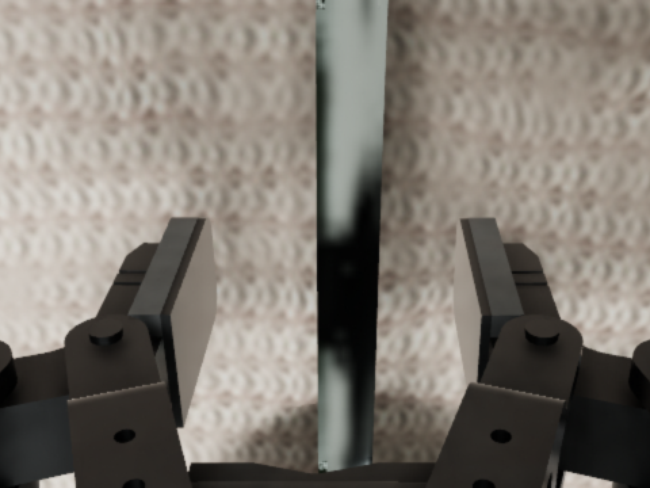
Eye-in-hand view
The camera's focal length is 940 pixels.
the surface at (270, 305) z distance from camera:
207 mm.
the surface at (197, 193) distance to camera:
195 mm.
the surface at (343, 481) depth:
112 mm.
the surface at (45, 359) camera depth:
143 mm.
